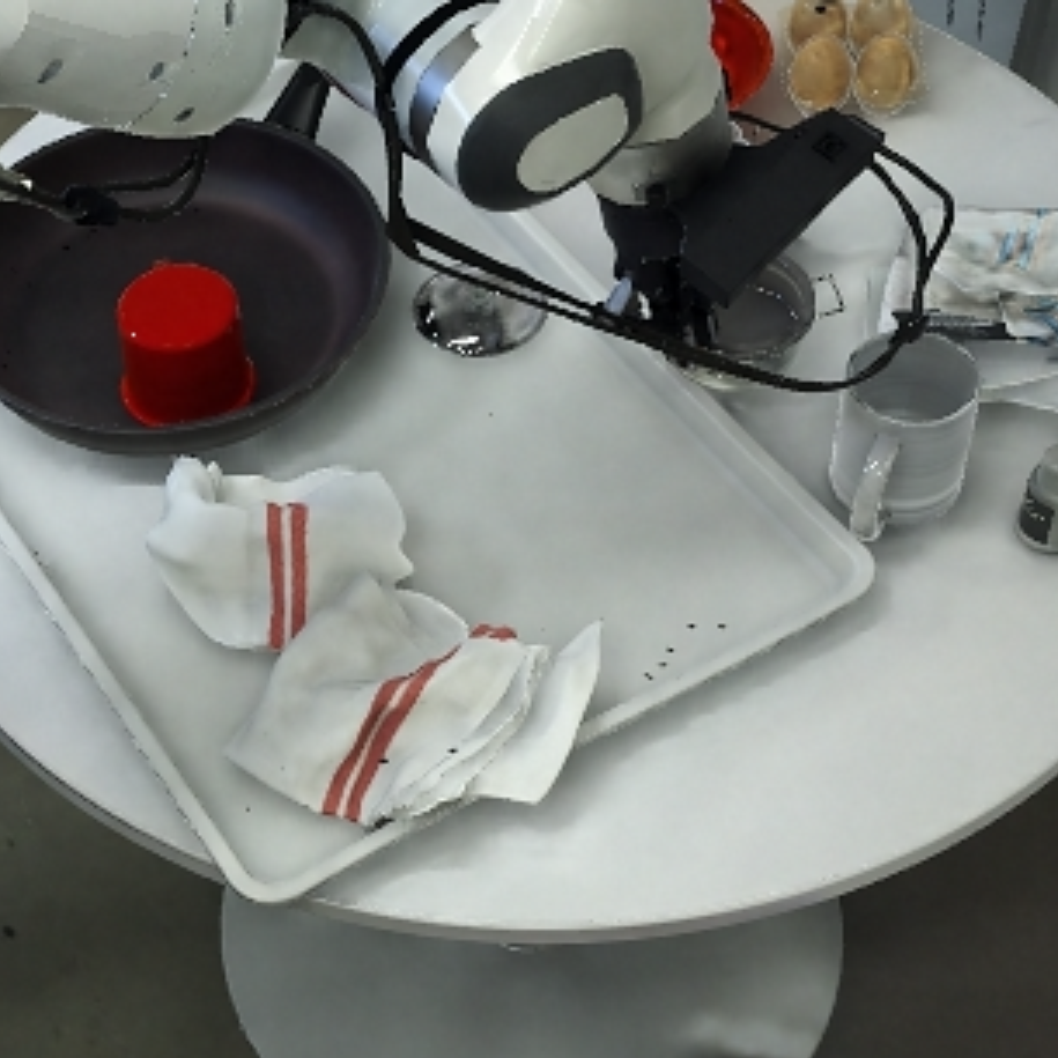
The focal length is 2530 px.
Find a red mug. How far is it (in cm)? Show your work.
Position in the image: (175, 372)
Endpoints: (121, 345), (242, 338)
Span in the image = sqrt((242 - 121)^2 + (345 - 338)^2) = 121 px
Physical span ≈ 7.9 cm
Distance from the camera = focal length * physical span / span in the image = 2530 * 7.9 / 121 = 165.2 cm
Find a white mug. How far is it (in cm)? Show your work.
Position in the image: (927, 393)
Endpoints: (836, 424), (967, 450)
Span in the image = sqrt((967 - 836)^2 + (450 - 424)^2) = 134 px
Physical span ≈ 8.0 cm
Distance from the camera = focal length * physical span / span in the image = 2530 * 8.0 / 134 = 151.0 cm
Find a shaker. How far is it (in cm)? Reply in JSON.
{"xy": [1056, 525], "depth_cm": 155.7}
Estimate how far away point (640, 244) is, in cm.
146.8
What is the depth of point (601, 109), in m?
1.329
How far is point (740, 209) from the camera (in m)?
1.405
